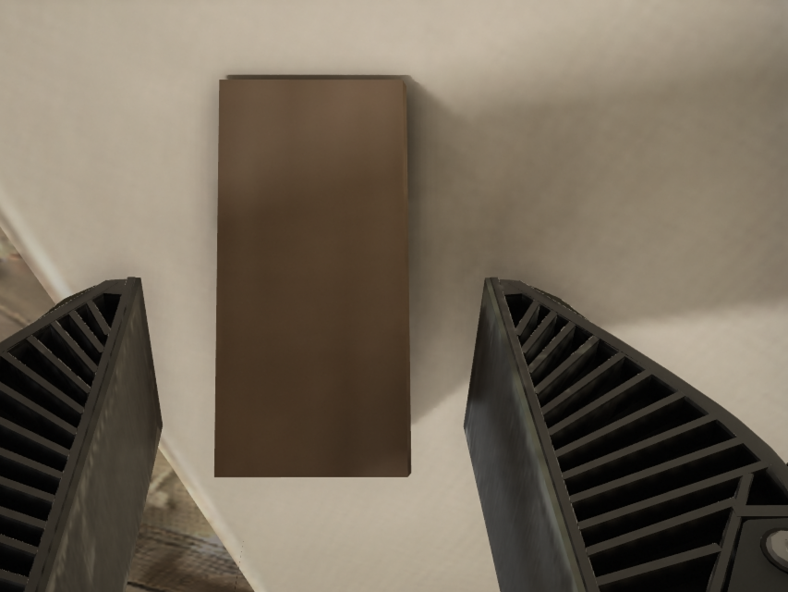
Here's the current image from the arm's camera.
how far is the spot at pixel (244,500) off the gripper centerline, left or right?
Left: 13 mm
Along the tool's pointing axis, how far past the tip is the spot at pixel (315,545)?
18 mm
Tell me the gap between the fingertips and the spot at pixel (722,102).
64 mm
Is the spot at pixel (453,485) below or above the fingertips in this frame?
Below
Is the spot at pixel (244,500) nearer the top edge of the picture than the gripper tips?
Nope
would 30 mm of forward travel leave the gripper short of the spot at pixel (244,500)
Nope
